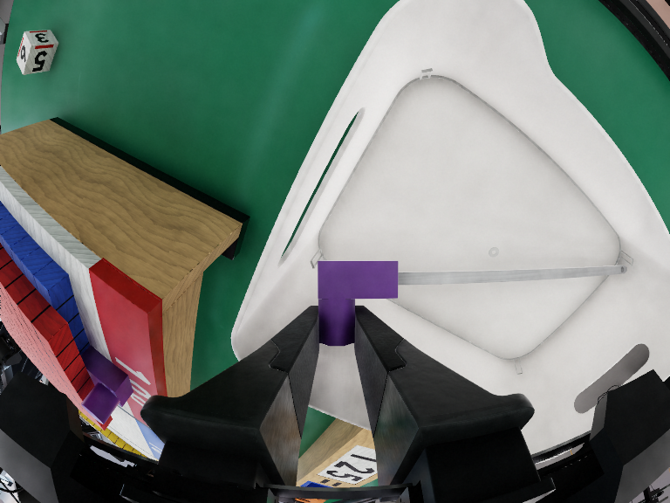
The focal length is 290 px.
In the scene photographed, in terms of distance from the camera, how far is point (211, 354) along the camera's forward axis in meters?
0.24

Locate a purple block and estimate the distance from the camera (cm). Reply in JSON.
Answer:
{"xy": [336, 316], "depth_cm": 10.4}

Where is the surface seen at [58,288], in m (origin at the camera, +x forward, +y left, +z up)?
(0.087, 0.123, -0.017)

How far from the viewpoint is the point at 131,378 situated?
4.89 inches

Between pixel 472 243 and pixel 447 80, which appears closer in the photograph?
pixel 447 80

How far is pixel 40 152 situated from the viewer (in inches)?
4.42

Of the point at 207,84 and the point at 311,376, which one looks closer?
the point at 311,376

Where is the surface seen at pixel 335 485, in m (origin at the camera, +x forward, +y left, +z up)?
(0.254, 0.000, -0.265)

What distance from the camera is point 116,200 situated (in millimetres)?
120

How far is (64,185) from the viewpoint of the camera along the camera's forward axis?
10.6 cm

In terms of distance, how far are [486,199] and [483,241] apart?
0.02m

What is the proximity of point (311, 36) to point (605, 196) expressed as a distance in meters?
0.16

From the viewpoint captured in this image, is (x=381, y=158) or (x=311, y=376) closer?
(x=311, y=376)

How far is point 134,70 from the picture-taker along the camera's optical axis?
0.13m

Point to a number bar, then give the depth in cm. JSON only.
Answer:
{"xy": [366, 466], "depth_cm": 20.8}

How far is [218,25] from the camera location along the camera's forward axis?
112 mm

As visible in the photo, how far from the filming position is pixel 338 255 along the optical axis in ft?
0.53

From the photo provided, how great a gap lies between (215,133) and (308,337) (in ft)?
0.40

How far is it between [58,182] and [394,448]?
0.19 meters
